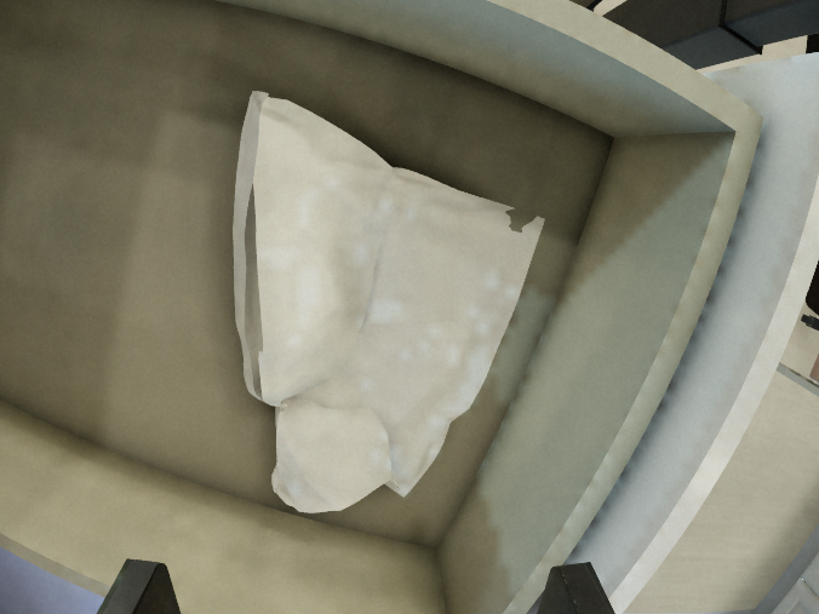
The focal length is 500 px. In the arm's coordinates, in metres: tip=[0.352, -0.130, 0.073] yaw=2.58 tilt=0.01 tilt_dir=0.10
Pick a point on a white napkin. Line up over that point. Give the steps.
White napkin: pixel (362, 309)
Spot straight below the gripper: (361, 333)
Gap right in the picture ~ 0.001 m
Gap up in the picture ~ 0.012 m
Picture right, in the arm's axes = (cos(yaw), sin(yaw)) = (cos(2.58), sin(2.58)) = (-0.846, 0.533)
Picture up, in the arm's axes = (-sin(yaw), cos(yaw)) = (-0.533, -0.846)
Move = gap right * picture right + gap up * picture up = 0.001 * (-0.846, 0.533) + 0.012 * (-0.533, -0.846) = (-0.007, -0.010) m
Target = tip + move = (0.352, -0.130) + (-0.007, -0.010) = (0.345, -0.140) m
Length of the move = sqrt((-0.007)**2 + (-0.010)**2) = 0.012 m
Lined up before moving (within 0.02 m)? 0.012 < 0.02, so yes
